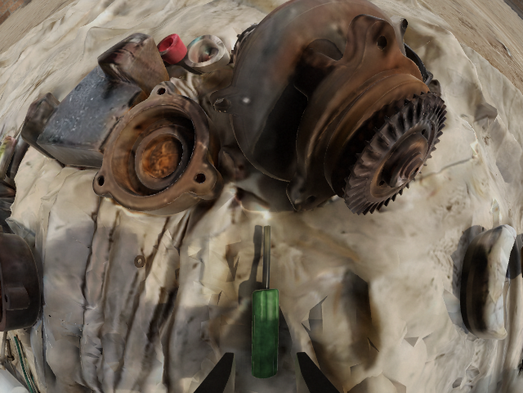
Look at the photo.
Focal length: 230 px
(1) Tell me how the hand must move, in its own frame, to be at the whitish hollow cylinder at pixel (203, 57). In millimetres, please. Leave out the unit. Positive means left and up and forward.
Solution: [61, 193, 147]
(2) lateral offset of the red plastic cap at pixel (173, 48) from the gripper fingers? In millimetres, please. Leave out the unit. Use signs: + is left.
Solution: 81
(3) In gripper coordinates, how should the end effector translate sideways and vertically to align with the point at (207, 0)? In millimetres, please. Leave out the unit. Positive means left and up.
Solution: [78, 321]
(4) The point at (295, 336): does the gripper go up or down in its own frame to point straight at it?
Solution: down
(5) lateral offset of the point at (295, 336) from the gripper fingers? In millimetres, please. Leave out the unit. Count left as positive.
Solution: -18
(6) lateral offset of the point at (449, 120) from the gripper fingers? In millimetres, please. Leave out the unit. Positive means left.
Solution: -160
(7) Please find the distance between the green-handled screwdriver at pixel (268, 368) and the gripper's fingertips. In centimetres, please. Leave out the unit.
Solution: 1.6
